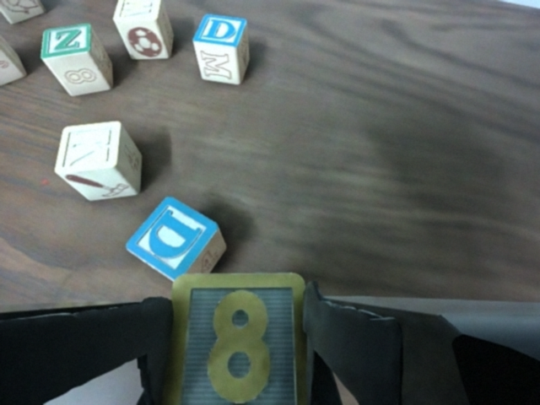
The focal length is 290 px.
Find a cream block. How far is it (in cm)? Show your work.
Location: (105, 156)
Edge pixels: (94, 124), (102, 199)
Span in the image = √((102 − 94)² + (199 − 124)²) = 75 px
Physical span ≈ 4.2 cm
Depth = focal length × physical span ÷ span in the image = 290 × 4.2 ÷ 75 = 16.2 cm
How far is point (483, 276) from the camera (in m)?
0.152
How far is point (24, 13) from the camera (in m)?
0.242
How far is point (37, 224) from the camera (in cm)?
16.4
